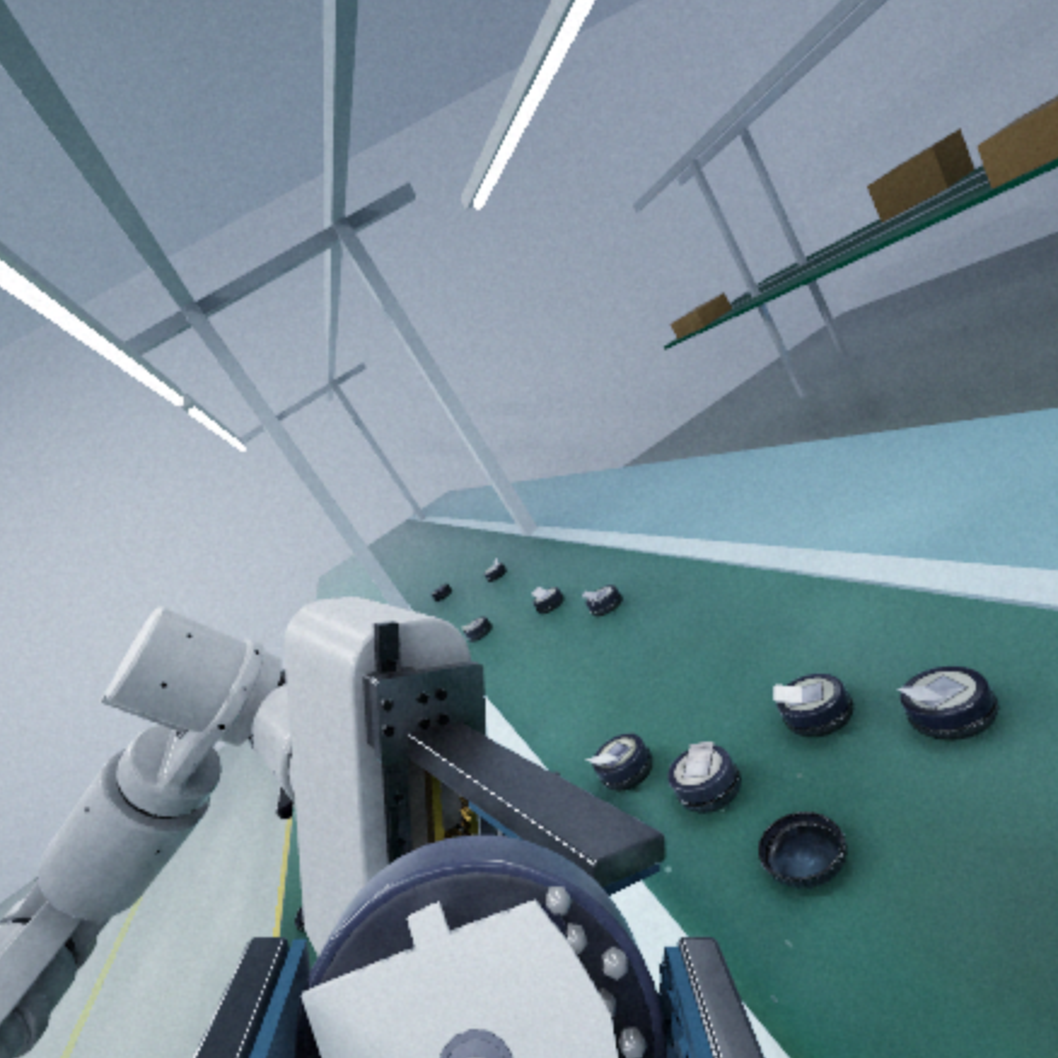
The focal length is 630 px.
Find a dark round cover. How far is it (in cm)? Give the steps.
Location: (800, 865)
Endpoints: (758, 850), (847, 850)
Size in the image = 847 - 758 = 89 px
Actual size ≈ 5.8 cm
Depth = focal length * actual size / size in the image = 630 * 5.8 / 89 = 41.1 cm
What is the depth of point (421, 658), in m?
0.21
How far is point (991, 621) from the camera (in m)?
0.51
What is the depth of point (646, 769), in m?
0.57
